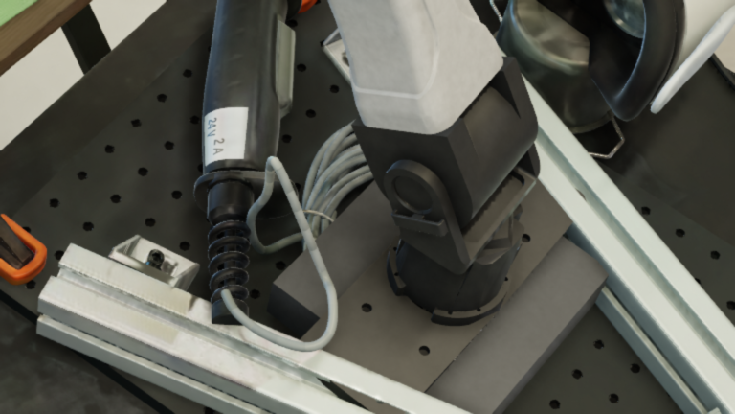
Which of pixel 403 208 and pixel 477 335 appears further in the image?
pixel 477 335

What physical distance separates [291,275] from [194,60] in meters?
0.184

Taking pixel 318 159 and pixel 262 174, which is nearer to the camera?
pixel 262 174

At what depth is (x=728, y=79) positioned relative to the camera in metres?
1.227

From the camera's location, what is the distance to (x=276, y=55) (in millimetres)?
1114

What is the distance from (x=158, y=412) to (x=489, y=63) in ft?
0.890

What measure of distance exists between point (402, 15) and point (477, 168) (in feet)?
0.307

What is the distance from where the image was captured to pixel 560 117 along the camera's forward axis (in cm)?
117.5

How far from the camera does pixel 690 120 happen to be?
3.962ft

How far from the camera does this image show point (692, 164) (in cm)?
118.7

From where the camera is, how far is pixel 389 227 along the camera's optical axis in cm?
106.8

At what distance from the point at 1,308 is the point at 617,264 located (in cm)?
35.1

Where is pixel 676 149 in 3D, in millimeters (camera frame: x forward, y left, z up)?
(1192, -197, 36)

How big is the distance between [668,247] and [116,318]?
0.347 metres

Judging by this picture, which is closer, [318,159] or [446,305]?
[446,305]

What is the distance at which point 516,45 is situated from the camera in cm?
115.1

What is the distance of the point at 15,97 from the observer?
204.5 cm

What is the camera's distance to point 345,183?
3.624 ft

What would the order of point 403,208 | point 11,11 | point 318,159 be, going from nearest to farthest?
1. point 403,208
2. point 318,159
3. point 11,11

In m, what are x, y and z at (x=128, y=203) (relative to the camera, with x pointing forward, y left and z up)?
(1.087, 0.139, 0.002)

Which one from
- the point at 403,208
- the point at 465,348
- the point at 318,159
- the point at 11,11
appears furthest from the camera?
the point at 11,11

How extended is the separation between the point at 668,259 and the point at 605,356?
0.067 meters

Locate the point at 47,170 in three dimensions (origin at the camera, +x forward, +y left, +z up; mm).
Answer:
(1104, 189, 22)
